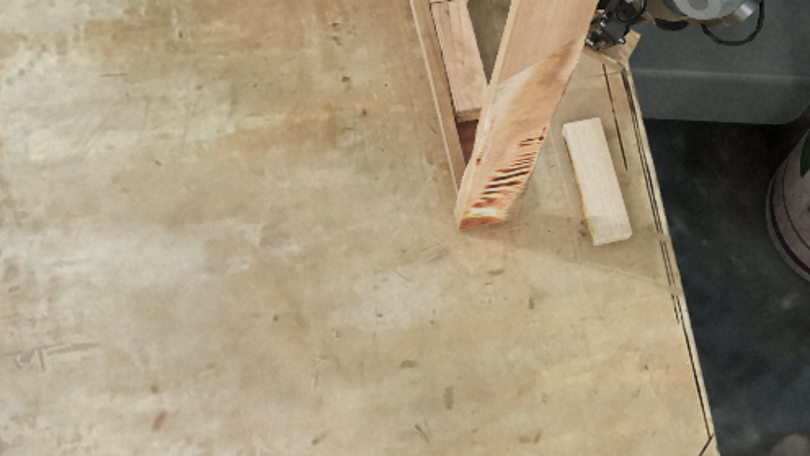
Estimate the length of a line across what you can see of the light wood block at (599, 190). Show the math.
Actual size: about 16.0 cm
Opposite edges: (580, 121), (613, 241)
Size in pixels = sqrt((613 - 580)^2 + (241 - 121)^2) = 124 px
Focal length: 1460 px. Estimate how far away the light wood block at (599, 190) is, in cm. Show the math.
Depth = focal length * actual size / size in pixels = 1460 * 16.0 / 124 = 188.4 cm
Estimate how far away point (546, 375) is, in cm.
174.0
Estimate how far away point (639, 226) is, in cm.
182.9
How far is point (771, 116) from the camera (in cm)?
265.5
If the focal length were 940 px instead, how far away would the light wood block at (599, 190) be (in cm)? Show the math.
Depth = focal length * actual size / size in pixels = 940 * 16.0 / 124 = 121.3 cm
